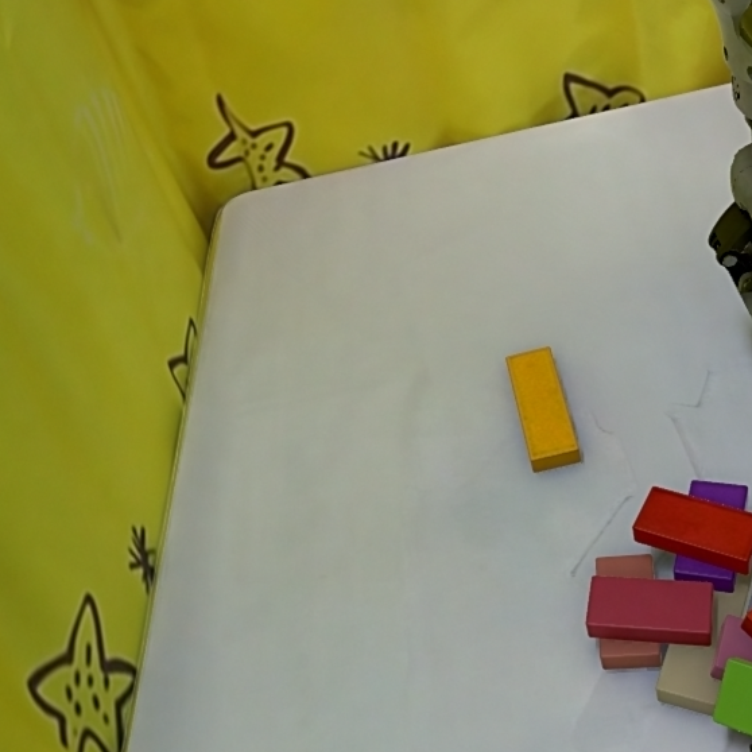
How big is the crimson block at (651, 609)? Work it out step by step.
Real size ≈ 6.0 cm
Opposite edges: (587, 605), (712, 614)
Apparent size = √((712 − 587)² + (614 − 605)²) = 125 px
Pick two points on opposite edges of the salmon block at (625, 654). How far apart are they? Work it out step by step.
Real size ≈ 2.9 cm
Opposite edges: (600, 654), (660, 654)
Apparent size = 660 − 600 = 60 px
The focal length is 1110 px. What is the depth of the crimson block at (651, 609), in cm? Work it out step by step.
Depth = focal length × real size ÷ apparent size = 1110 × 6.0 ÷ 125 = 53.3 cm
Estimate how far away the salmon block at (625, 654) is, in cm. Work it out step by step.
Depth = focal length × real size ÷ apparent size = 1110 × 2.9 ÷ 60 = 53.6 cm
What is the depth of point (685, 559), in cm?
55.6
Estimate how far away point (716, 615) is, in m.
0.544
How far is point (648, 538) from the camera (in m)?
0.560
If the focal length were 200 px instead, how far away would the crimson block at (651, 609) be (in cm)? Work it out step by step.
Depth = focal length × real size ÷ apparent size = 200 × 6.0 ÷ 125 = 9.6 cm
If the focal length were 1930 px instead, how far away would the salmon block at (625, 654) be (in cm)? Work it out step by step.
Depth = focal length × real size ÷ apparent size = 1930 × 2.9 ÷ 60 = 93.3 cm
